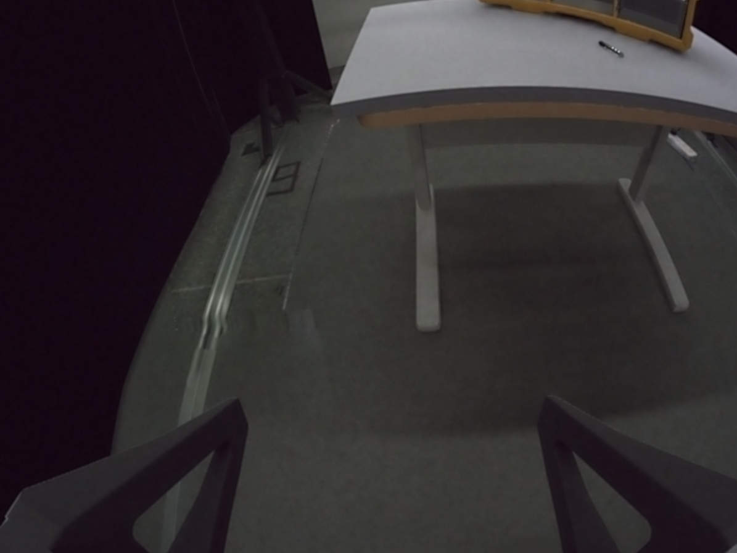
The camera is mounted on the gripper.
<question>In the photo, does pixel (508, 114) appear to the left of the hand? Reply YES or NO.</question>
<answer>NO.</answer>
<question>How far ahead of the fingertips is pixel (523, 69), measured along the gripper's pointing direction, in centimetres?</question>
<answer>~29.8 cm.</answer>
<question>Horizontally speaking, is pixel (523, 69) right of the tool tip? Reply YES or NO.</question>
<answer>YES.</answer>
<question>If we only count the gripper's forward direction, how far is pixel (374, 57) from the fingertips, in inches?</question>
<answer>~15.1 in.</answer>
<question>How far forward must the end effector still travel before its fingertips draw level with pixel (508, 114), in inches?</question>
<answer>~11.0 in.</answer>
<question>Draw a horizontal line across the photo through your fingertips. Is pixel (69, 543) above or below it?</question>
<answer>Below.</answer>
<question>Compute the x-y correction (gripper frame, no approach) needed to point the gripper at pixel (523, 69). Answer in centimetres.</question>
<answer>13.9 cm to the right / 16.9 cm up.</answer>
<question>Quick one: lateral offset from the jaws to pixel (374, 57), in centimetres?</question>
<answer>2.5 cm to the left.</answer>
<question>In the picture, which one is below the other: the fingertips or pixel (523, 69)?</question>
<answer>The fingertips.</answer>
